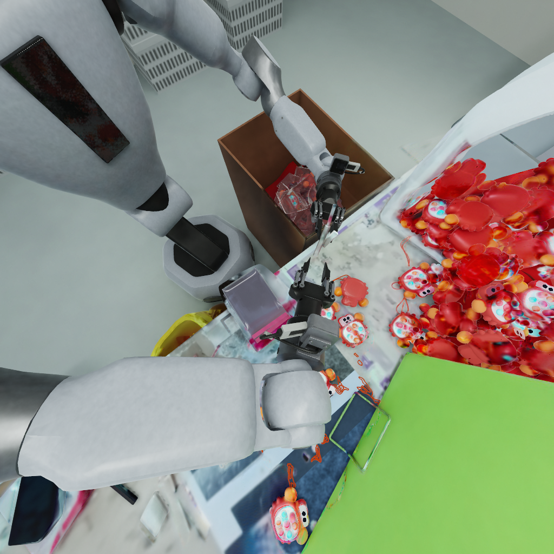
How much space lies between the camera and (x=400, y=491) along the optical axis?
36.4 centimetres

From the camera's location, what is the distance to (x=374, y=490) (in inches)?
16.05

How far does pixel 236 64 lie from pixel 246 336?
0.763 m

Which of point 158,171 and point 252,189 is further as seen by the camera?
point 252,189

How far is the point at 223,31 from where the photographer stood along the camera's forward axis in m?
0.419

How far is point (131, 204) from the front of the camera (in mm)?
490

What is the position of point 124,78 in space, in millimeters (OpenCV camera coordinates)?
(-254, -330, 312)

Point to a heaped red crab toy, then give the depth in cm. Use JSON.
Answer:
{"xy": [501, 308], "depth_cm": 43.6}

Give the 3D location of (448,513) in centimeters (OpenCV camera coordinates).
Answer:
(26.4, 36.3, 28.8)

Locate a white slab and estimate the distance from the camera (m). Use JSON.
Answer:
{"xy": [151, 518], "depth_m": 0.488}

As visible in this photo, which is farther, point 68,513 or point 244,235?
point 244,235

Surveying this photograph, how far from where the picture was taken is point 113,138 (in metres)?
0.335

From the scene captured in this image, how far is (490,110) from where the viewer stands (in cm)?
35.2

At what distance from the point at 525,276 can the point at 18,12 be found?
3.354ft

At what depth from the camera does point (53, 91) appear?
0.255 meters

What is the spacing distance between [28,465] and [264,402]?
0.197m

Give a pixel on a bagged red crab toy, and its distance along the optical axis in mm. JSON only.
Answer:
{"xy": [301, 205], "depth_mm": 1064}

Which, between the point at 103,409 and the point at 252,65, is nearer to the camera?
the point at 103,409

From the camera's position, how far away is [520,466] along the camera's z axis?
0.257m

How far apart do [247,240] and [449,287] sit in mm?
1009
